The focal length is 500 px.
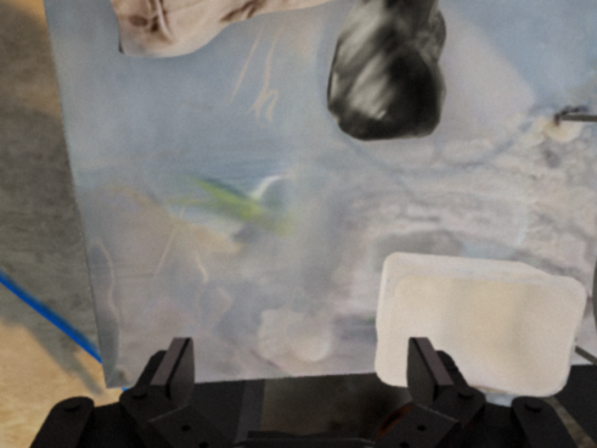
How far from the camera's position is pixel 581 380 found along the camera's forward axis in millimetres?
835

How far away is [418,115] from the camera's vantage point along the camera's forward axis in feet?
1.131

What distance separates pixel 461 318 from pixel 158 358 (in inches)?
10.58

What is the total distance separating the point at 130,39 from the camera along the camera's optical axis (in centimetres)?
32.4

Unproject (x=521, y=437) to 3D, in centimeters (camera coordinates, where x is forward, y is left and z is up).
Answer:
(14.1, -6.2, -6.0)

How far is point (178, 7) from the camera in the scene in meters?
0.311

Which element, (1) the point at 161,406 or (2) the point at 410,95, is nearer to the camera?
(1) the point at 161,406

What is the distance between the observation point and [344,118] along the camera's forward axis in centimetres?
34.6

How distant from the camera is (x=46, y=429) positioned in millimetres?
139

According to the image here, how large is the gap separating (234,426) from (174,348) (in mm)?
640

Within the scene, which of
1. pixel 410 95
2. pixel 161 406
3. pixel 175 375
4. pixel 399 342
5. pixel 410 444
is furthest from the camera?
pixel 399 342

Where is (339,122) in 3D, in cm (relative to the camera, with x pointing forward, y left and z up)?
(35.1, -2.9, 7.1)

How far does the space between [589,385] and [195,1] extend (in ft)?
2.730

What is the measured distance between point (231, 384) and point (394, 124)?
0.672 metres

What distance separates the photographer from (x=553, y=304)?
0.354 meters

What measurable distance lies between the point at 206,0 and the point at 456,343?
0.997ft

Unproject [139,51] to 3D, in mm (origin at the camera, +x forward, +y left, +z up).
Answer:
(326, 103, 111)

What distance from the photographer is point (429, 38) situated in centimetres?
32.1

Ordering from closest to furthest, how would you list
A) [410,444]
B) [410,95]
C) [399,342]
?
[410,444], [410,95], [399,342]

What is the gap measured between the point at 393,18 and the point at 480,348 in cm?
24.9

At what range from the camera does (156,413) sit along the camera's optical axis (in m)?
0.146

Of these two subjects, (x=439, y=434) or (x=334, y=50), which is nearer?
(x=439, y=434)

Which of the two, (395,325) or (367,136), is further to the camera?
(395,325)
